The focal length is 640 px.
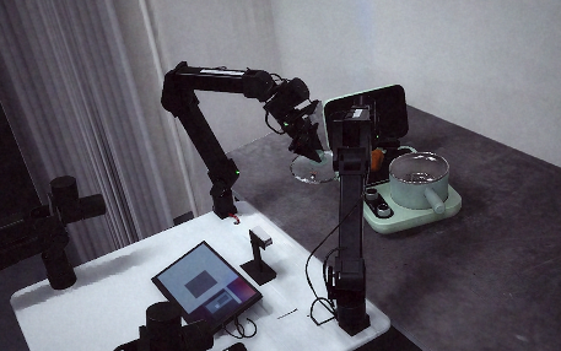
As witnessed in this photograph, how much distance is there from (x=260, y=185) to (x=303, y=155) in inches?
14.81

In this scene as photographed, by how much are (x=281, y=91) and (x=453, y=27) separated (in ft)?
2.415

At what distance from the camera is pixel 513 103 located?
195.7 cm

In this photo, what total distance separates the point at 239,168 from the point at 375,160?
48.2 cm

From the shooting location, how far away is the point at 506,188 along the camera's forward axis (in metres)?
1.839

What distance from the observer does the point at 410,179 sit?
5.849 ft

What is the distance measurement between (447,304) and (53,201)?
974 mm

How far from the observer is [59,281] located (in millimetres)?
1653

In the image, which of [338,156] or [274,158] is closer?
[338,156]

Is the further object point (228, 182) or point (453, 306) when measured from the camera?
point (228, 182)

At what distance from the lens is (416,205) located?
67.31 inches

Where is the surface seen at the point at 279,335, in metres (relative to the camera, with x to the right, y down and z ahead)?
(-0.003, 0.363, 1.453)

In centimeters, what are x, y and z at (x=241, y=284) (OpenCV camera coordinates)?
(-9.4, 26.1, 154.0)

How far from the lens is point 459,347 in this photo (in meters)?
1.371

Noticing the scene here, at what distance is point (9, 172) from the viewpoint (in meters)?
2.943

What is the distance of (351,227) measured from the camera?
141.7cm

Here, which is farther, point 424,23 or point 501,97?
point 424,23
